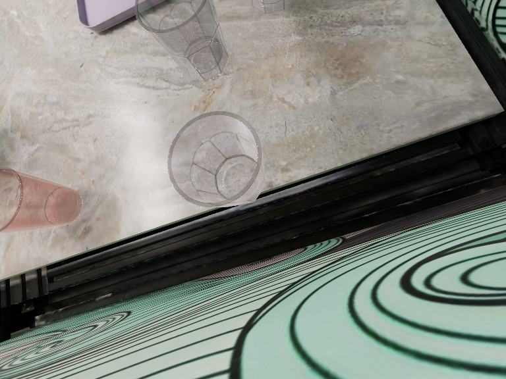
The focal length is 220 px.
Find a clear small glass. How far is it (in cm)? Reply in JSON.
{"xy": [228, 174], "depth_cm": 26.8}
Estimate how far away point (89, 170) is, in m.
0.323
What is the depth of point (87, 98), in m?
0.347
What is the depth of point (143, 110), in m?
0.321
